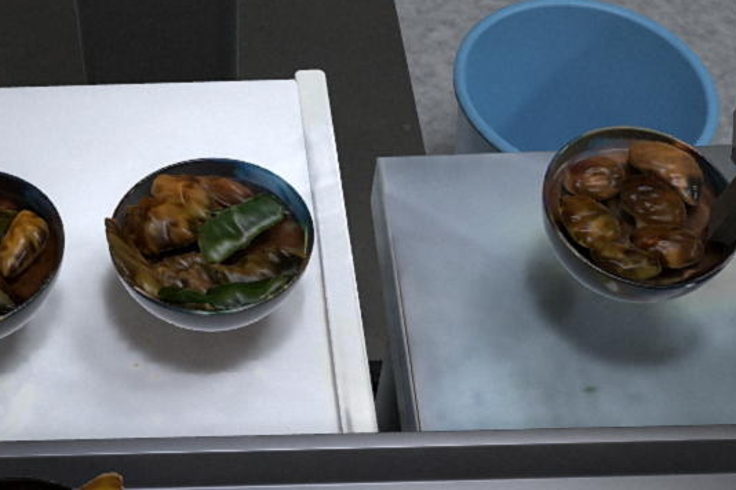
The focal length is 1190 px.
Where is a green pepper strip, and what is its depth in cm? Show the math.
Location: (215, 233)
Edges: (199, 248), (281, 201)
Size in the image = sqrt((281 - 199)**2 + (248 - 201)**2) = 95 px
True size ~ 5.1 cm
Distance from the camera = focal length * true size / size in the image = 1190 * 5.1 / 95 = 63.9 cm
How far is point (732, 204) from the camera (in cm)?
60.3
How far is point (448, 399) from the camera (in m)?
0.635
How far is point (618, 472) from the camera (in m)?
0.608
